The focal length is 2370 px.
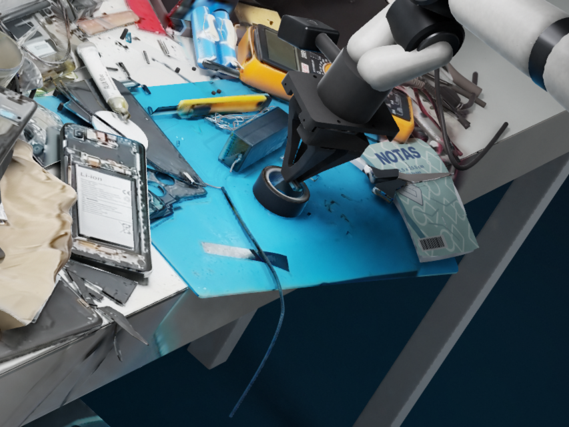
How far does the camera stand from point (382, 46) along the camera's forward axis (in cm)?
209.5

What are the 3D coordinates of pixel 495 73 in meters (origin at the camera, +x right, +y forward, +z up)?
(0.235, 2.633, 0.156)

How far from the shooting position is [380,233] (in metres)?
2.259

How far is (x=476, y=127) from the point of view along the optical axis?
8.227 ft

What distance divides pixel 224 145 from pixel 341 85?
0.155m

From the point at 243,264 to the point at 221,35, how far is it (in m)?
0.340

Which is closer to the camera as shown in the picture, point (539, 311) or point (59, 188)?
point (59, 188)

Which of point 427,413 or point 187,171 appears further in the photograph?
point 427,413

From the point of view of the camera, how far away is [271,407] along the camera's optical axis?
129.73 inches

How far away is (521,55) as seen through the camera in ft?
6.382

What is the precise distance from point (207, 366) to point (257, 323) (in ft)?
0.553

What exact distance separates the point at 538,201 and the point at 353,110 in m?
0.893

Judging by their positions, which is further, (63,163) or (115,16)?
(115,16)

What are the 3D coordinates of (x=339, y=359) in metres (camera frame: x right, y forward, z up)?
(0.080, 3.467, -0.213)

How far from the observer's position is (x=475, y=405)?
3541mm

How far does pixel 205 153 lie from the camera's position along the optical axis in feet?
7.232

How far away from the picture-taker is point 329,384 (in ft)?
11.172

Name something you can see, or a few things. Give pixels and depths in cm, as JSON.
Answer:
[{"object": "white tube", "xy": [112, 93], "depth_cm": 217.0}, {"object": "opened phone", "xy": [111, 171], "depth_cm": 206.3}, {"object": "dark cable", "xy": [265, 258], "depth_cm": 210.5}]
